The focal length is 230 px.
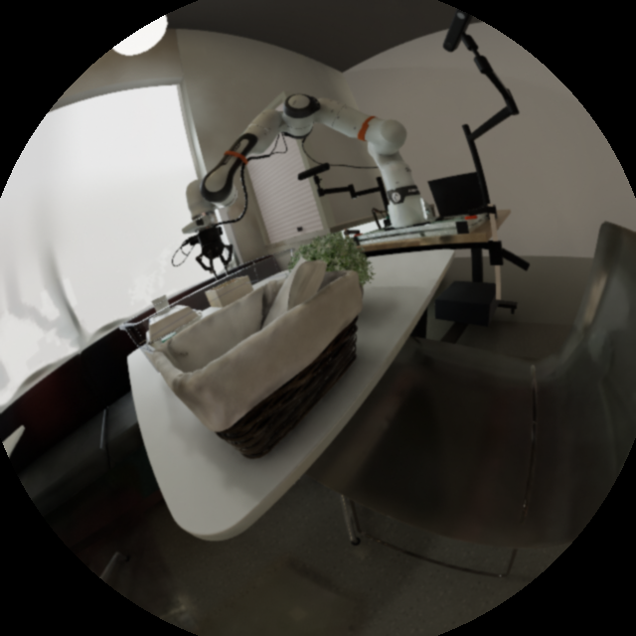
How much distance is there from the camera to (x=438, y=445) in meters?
0.38

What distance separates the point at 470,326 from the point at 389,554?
1.47 metres

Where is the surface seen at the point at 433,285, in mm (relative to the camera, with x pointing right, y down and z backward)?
(197, -55, -362)

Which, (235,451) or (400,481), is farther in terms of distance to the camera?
(400,481)

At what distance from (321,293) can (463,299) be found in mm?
1489

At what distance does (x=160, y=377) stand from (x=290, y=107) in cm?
81.7

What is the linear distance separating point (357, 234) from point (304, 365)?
899 mm

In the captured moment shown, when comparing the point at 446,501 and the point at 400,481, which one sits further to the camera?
the point at 400,481

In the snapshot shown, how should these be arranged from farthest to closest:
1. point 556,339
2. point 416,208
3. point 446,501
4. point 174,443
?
point 556,339
point 416,208
point 446,501
point 174,443

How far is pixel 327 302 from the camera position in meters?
0.18

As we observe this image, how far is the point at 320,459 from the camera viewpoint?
1.344ft

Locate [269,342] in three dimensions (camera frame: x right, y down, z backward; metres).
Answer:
(-0.030, 0.015, -0.142)

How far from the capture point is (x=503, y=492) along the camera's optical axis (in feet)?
0.77

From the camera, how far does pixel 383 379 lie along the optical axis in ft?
1.92

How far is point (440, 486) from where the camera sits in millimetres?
298

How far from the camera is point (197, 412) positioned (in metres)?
0.12

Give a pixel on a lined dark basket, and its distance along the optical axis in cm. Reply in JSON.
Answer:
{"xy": [238, 404], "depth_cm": 12.7}

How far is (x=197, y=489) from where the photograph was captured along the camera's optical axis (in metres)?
0.13
